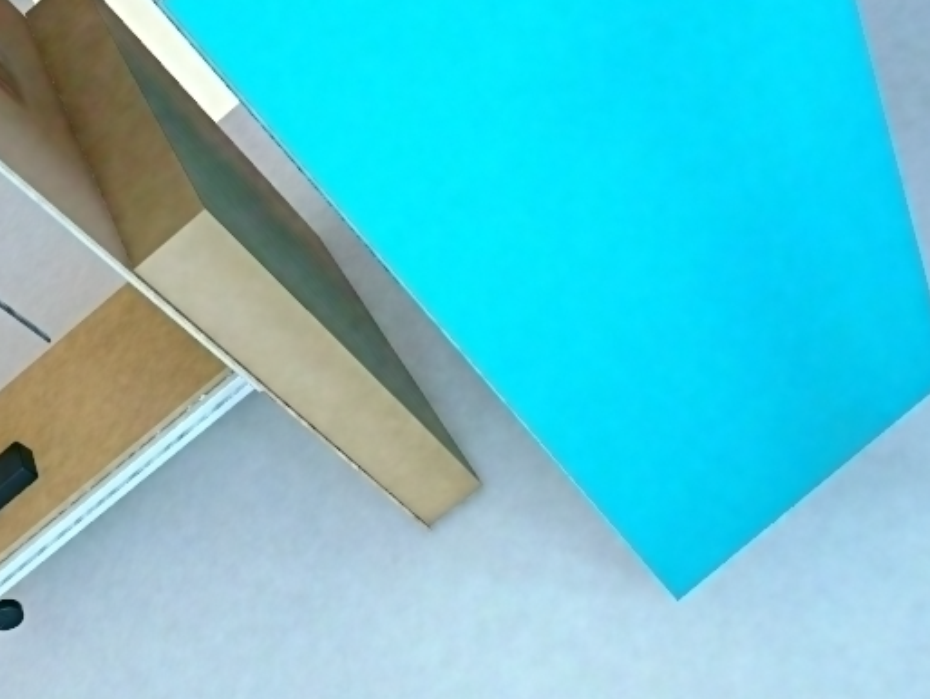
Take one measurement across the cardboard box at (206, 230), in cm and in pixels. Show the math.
Actual size: about 76.2 cm
Edges: (38, 45), (455, 505)
Apparent size = sqrt((455 - 38)^2 + (505 - 45)^2) = 621 px
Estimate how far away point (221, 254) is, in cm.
105.4
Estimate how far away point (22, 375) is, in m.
1.885
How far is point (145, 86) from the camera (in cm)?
124.0
